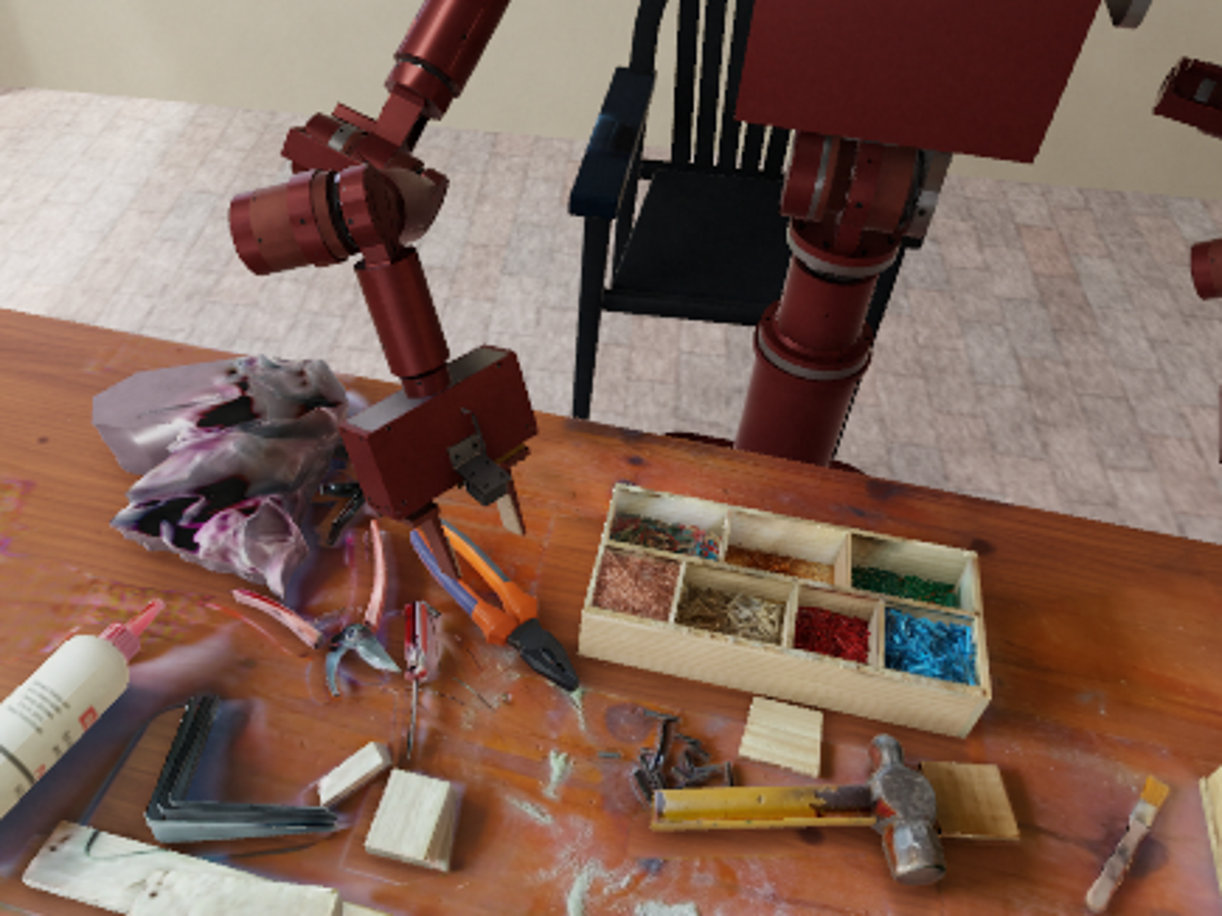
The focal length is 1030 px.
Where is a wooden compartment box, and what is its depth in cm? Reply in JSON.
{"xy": [611, 642], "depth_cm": 83.5}
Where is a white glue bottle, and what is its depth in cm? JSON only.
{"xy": [46, 709], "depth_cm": 74.8}
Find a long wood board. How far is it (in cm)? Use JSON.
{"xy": [116, 869], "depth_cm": 71.1}
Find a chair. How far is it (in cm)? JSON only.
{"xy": [712, 245], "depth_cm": 190.2}
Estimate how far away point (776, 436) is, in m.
1.315
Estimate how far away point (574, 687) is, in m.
0.827
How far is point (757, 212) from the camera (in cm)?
198.7
